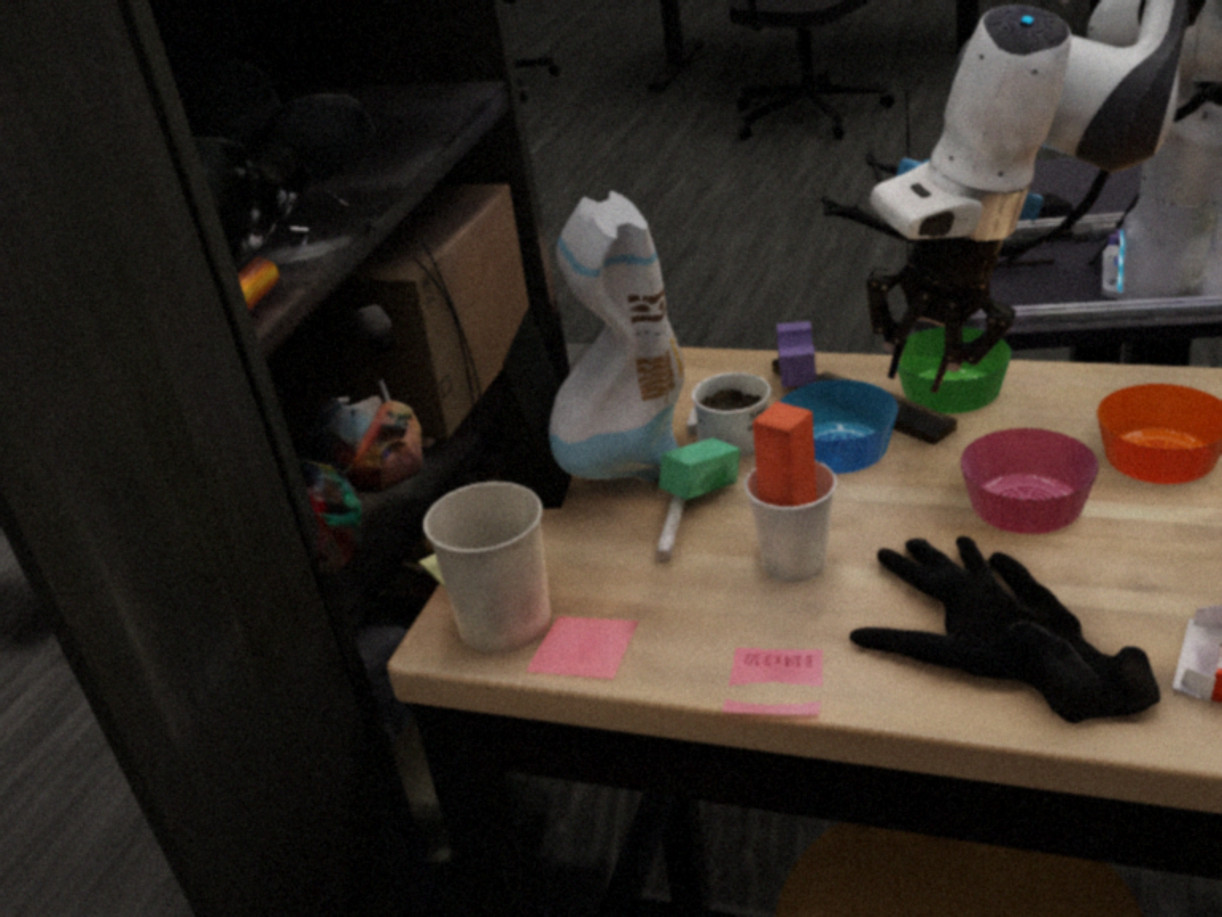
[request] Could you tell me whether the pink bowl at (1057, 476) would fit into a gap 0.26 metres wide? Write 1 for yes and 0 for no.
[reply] 1
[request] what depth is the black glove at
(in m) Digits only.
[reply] 1.044
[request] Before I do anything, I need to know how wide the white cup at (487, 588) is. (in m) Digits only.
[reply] 0.088
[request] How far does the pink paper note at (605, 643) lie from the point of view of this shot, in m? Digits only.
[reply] 1.135
